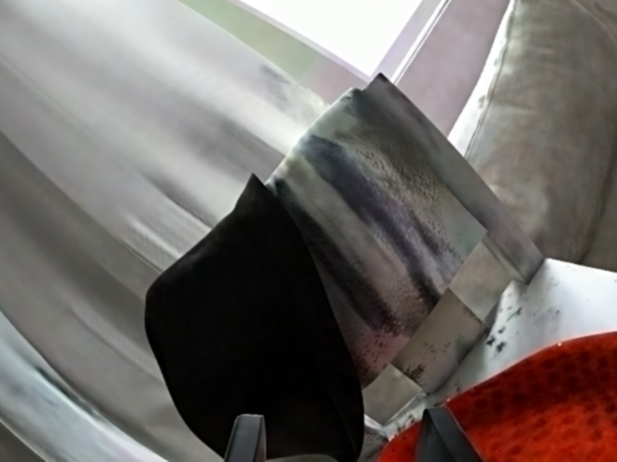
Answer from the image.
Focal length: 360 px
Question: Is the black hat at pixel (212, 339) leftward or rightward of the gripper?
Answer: left

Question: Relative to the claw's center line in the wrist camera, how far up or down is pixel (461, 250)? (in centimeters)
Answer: 1.4 cm up

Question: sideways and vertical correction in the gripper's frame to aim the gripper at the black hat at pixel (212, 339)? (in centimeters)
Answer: 7.1 cm left and 3.7 cm down

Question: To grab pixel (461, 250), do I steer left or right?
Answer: right

